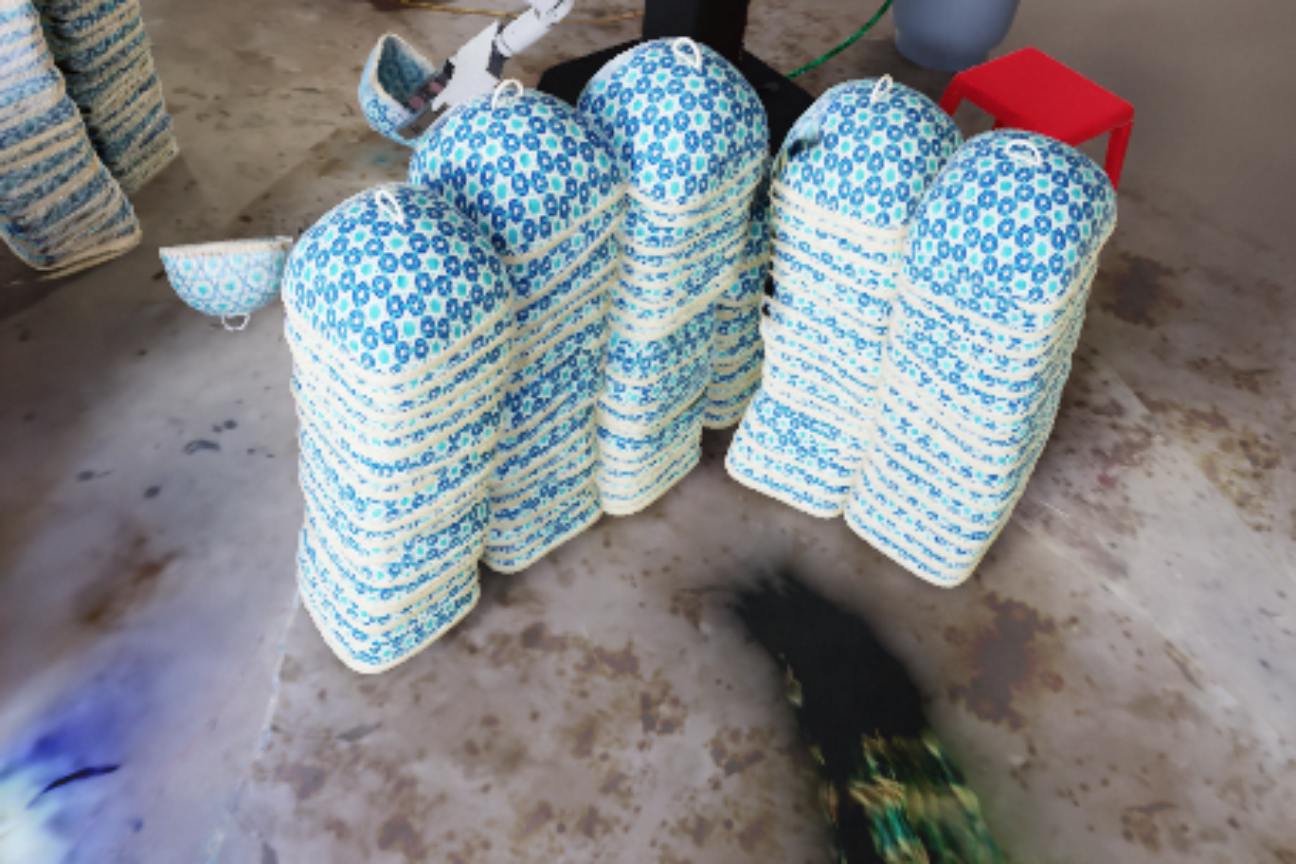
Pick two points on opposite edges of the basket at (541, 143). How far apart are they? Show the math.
Real size ≈ 20.8 cm
Edge pixels: (449, 108), (582, 221)
Size in pixels = sqrt((582 - 449)^2 + (221 - 108)^2) = 175 px
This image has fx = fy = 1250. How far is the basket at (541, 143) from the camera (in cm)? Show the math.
Distance = focal length * real size / size in pixels = 1250 * 20.8 / 175 = 148.6 cm
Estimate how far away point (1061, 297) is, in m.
1.522
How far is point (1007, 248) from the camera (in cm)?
150.2
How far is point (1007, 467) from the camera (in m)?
1.719
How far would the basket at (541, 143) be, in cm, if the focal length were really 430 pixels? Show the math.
Distance = focal length * real size / size in pixels = 430 * 20.8 / 175 = 51.1 cm
